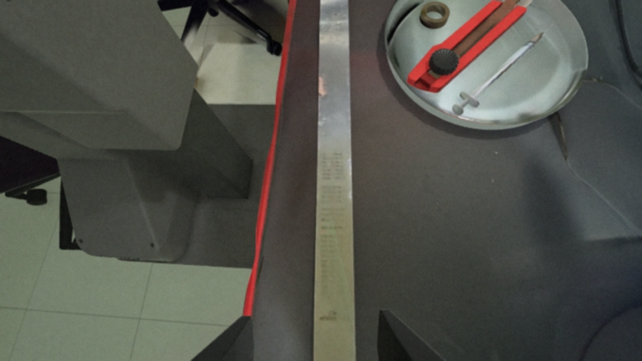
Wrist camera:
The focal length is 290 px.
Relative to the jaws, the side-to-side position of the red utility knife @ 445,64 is 10 cm right.
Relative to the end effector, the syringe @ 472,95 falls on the right.
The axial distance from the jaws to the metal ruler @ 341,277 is 10 cm.
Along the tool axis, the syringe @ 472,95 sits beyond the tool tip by 16 cm.
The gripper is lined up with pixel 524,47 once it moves 17 cm right and 11 cm up.
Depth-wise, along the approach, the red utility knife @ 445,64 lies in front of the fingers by 16 cm.
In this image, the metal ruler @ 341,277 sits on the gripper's right.
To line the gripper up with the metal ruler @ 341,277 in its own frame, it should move 2 cm right and 5 cm down.
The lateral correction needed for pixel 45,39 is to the left.
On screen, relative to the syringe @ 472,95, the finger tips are lower.
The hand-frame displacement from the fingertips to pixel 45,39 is 23 cm left, 11 cm up and 20 cm forward.
